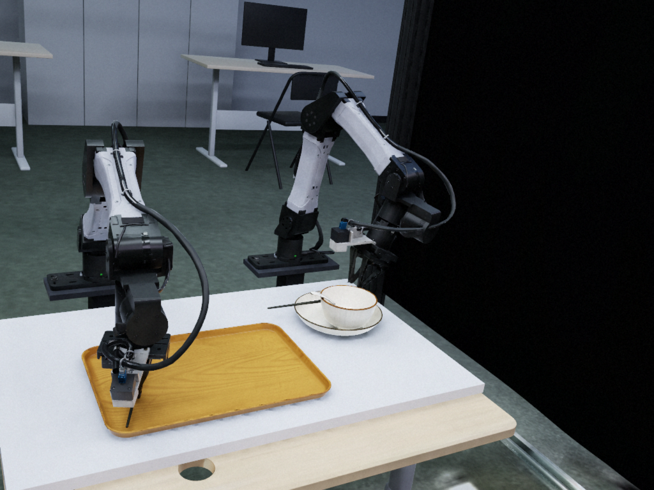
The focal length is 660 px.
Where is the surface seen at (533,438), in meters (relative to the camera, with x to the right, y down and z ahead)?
(0.679, 0.637, 2.156)

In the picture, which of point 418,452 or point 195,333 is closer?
point 195,333

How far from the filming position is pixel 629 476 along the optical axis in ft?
5.981

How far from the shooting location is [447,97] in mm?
2442

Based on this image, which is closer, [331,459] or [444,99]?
[331,459]

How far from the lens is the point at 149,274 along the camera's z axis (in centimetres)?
94.4

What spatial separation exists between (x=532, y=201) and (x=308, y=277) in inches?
52.48

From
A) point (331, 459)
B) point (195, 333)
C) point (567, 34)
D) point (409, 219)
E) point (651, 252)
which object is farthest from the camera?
point (567, 34)

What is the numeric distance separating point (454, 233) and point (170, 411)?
1.589 m

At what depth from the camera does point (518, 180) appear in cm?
215.6

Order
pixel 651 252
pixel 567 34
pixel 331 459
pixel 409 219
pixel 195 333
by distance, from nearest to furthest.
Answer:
pixel 195 333 < pixel 331 459 < pixel 409 219 < pixel 651 252 < pixel 567 34

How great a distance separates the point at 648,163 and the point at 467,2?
3.040 feet

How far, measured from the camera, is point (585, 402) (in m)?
1.949

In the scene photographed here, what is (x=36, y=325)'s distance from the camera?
4.042ft

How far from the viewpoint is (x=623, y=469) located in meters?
1.841

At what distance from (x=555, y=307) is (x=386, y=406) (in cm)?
110.9

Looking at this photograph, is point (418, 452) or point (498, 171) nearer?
point (418, 452)

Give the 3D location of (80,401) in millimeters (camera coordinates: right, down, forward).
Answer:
(-385, 245, 1025)

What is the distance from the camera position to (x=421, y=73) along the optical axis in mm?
2529

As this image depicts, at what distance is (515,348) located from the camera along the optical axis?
86.06 inches

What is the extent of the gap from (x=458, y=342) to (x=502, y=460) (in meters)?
0.510

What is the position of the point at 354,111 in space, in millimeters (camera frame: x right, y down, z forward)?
(58, -284, 1391)

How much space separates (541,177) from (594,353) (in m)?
0.565
